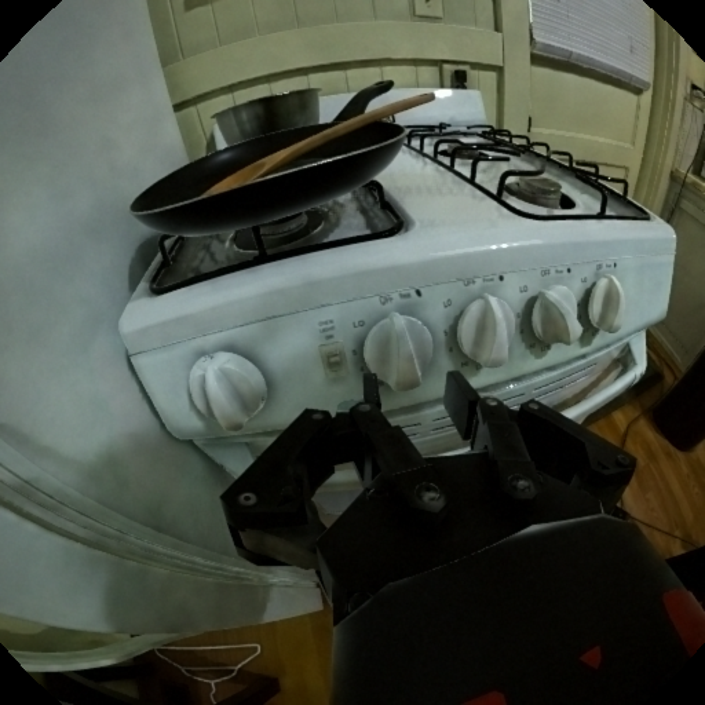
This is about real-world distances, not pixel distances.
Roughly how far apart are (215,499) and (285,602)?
0.295m

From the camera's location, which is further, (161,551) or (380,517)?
(161,551)

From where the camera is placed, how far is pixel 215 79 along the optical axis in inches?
17.09

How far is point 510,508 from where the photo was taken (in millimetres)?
67

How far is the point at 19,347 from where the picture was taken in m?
0.132

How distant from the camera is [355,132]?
0.303m

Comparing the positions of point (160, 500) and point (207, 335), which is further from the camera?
point (160, 500)

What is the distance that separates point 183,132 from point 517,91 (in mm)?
822

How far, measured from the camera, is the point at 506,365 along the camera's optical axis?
0.249 metres

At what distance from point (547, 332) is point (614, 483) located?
182mm

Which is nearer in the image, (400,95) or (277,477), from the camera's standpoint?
(277,477)

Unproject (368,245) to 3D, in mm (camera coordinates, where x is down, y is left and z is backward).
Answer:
(-76, -11, -215)

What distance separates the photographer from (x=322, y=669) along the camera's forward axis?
23.01 inches

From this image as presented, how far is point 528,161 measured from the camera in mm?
432

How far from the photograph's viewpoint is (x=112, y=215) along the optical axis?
0.862 ft

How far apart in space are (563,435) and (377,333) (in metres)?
0.138

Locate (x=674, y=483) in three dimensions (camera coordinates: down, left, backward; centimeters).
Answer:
(53.0, -129.7, -70.4)
